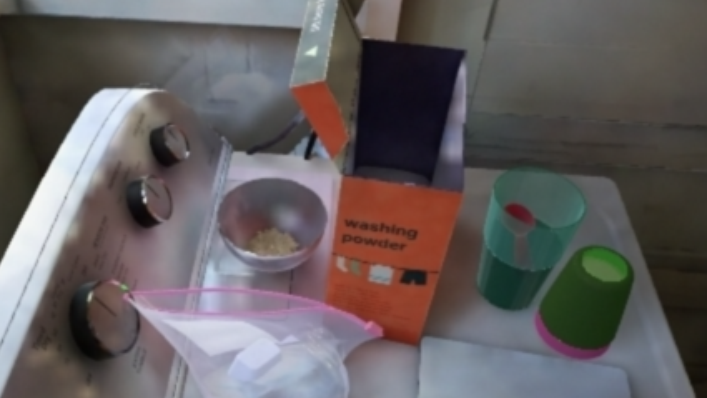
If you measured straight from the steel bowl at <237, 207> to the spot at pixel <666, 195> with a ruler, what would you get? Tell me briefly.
About 0.751 m, straight-line.

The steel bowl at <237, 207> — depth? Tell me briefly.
Estimated at 0.801 m.

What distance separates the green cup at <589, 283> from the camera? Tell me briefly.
Estimated at 0.694 m.

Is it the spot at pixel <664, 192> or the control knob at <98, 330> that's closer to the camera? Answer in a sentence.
The control knob at <98, 330> is closest.

